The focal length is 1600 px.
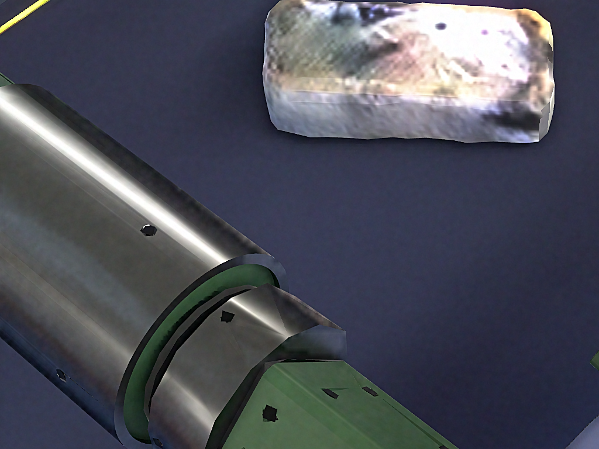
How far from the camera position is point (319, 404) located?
0.36m

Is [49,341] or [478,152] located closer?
[49,341]

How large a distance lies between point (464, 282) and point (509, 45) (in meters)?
0.10

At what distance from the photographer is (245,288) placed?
1.279ft

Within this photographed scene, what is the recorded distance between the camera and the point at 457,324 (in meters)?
0.68

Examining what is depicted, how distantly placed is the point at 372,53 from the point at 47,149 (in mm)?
298

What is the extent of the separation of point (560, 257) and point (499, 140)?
5.9 centimetres

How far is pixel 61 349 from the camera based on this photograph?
38.7 centimetres

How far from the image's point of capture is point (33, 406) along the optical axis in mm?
669

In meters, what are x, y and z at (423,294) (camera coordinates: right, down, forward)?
(0.053, 0.030, 0.684)

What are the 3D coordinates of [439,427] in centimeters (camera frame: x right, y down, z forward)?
(5.8, 8.4, 66.0)

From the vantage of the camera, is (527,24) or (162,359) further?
(527,24)

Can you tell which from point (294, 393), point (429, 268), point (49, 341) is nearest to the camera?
point (294, 393)

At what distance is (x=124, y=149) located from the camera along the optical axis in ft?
1.38

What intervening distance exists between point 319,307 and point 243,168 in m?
0.07

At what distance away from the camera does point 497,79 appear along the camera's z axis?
0.68 metres

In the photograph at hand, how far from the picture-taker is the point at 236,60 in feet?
2.40
